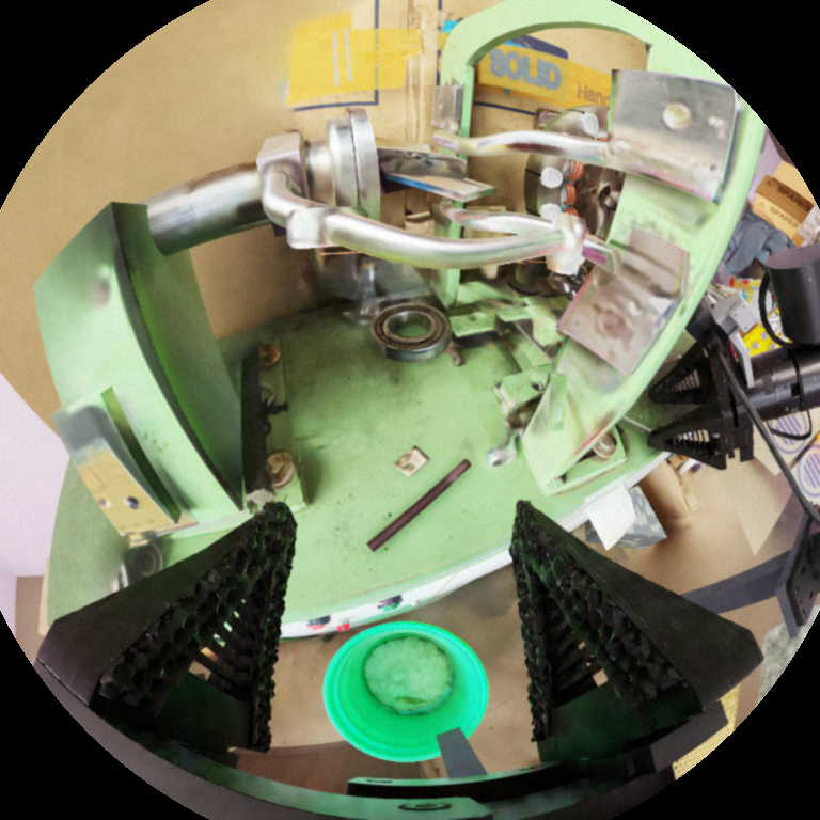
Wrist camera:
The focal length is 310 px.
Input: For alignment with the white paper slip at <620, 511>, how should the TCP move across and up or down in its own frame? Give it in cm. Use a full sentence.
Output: The sideways and vertical offset from the gripper's axis to the white paper slip at <620, 511> is 18.8 cm right and 11.0 cm down.
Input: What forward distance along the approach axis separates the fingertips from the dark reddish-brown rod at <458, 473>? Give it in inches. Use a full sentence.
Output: Ignoring sideways offset, the dark reddish-brown rod at <458, 473> is ahead of the fingertips along the gripper's pointing direction by 4.2 in.
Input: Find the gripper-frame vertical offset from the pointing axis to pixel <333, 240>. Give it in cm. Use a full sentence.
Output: The up/down offset of pixel <333, 240> from the tool axis, in the gripper's own frame, is 7.9 cm up.
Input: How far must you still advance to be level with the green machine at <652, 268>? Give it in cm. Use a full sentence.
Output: For the fingertips to be even with the green machine at <652, 268>, the arm must advance 3.5 cm.
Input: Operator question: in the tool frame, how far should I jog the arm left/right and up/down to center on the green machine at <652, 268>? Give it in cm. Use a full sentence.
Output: The in-plane displacement from the gripper axis to the green machine at <652, 268> amounts to 9.5 cm right and 8.1 cm up.
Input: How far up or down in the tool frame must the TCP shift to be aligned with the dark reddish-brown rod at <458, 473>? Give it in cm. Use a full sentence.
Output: For the arm to point straight at the dark reddish-brown rod at <458, 473>, its up/down shift in the end effector's frame is 6.9 cm down.
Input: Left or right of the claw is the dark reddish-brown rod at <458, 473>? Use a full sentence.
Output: The side of the gripper that the dark reddish-brown rod at <458, 473> is on is the right.
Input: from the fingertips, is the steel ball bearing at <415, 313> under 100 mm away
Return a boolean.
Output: false
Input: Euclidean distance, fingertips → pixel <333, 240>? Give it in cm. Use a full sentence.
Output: Measured at the fingertips, my distance to pixel <333, 240> is 8.5 cm.
